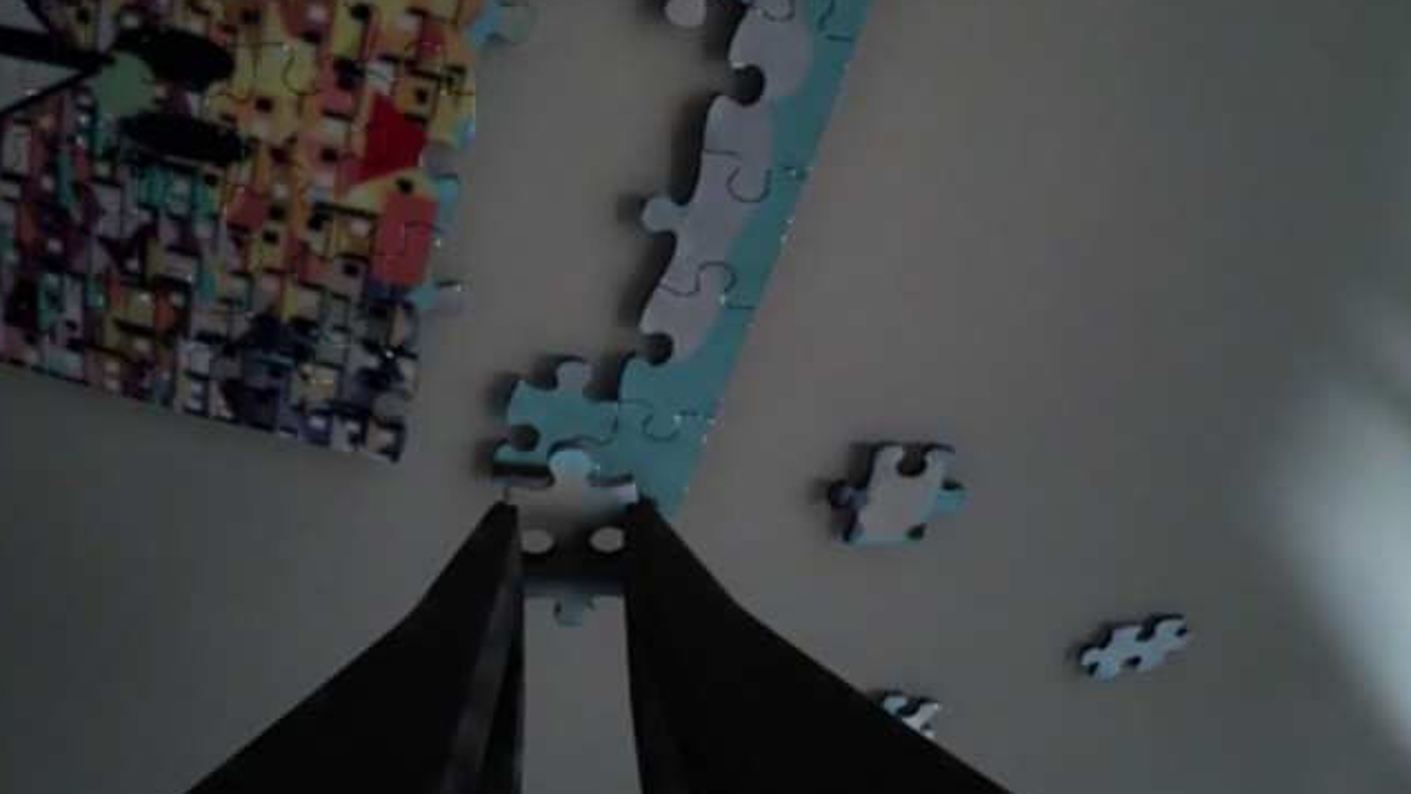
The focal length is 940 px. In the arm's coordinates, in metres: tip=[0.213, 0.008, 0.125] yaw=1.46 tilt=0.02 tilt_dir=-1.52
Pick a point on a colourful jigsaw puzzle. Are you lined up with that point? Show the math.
Colourful jigsaw puzzle: pixel (32, 45)
Going straight down, the gripper lands at: (571, 423)
Gap right in the image ≈ -0.073 m
Gap up in the image ≈ 0.060 m
Image right, in the arm's axes = (cos(yaw), sin(yaw)) = (cos(1.46), sin(1.46)) = (0.111, 0.994)
Image up, in the arm's axes = (-sin(yaw), cos(yaw)) = (-0.994, 0.111)
Move = gap right × image right + gap up × image up = -0.073 × (0.111, 0.994) + 0.060 × (-0.994, 0.111) = (-0.068, -0.066) m
Target = tip + move = (0.213, 0.008) + (-0.068, -0.066) = (0.145, -0.058) m
Distance to move = √((-0.068)² + (-0.066)²) = 0.095 m
Lined up (within 0.02 m)? 0.095 ≥ 0.02, so no
